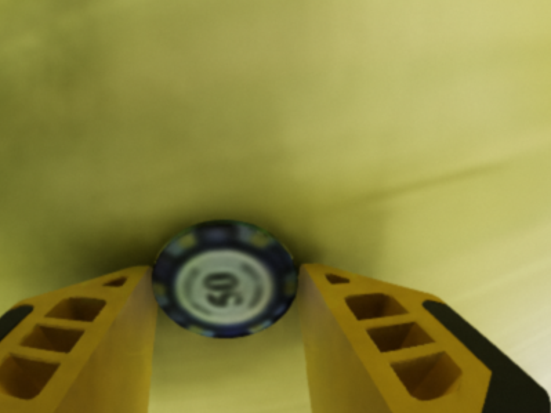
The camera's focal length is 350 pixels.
Compute the norm of the vector from the poker chip seen at x=250, y=278 to point x=140, y=140. (in inches) Tell me briefly.
=> Just about 1.8 in.
Compute the norm of the vector from point x=461, y=100 to point x=478, y=184. (in inches) Tell me briefly.
=> Just about 1.1 in.
Compute the norm of the vector from point x=539, y=282 to point x=21, y=136. (in inches) Tell me briefly.
=> Just about 7.6 in.
Compute the norm of the vector from point x=245, y=82 to point x=269, y=10. (in inches) Tell me briefly.
=> Just about 0.7 in.
Find the difference in distance from the camera, the poker chip seen at x=250, y=278 versus point x=269, y=10. (in inches) Tell me briefly.
=> Roughly 1.0 in.
How much further from the lens than point x=21, y=136 is point x=539, y=282, in inches? Tell me briefly.
=> Around 2.0 in deeper.
How far is point x=245, y=82 from me, looking through this camera, in inches? Tell me briefly.
=> Approximately 2.8 in.
